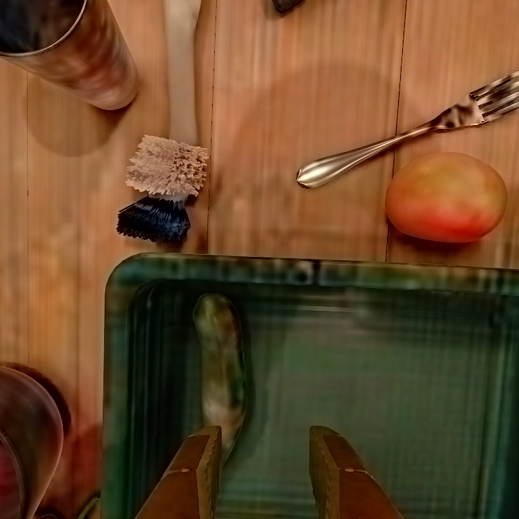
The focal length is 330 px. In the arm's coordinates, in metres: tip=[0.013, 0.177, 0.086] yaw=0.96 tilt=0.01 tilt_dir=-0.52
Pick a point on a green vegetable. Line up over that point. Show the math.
Green vegetable: at (217, 406)
Where the gripper would land: (262, 361)
Gap right in the picture ≈ -0.034 m
Gap up in the picture ≈ -0.020 m
Picture right, in the arm's axes = (cos(yaw), sin(yaw)) = (cos(0.96), sin(0.96)) = (0.574, 0.819)
Picture up, in the arm's axes = (-sin(yaw), cos(yaw)) = (-0.819, 0.574)
Move = gap right * picture right + gap up * picture up = -0.034 * (0.574, 0.819) + (-0.020) * (-0.819, 0.574) = (-0.003, -0.039) m
New position = tip + move = (0.013, 0.177) + (-0.003, -0.039) = (0.010, 0.138) m
Length of the move = sqrt((-0.003)^2 + (-0.039)^2) = 0.039 m
Lined up before the move (within 0.02 m)? 0.039 >= 0.02, so no
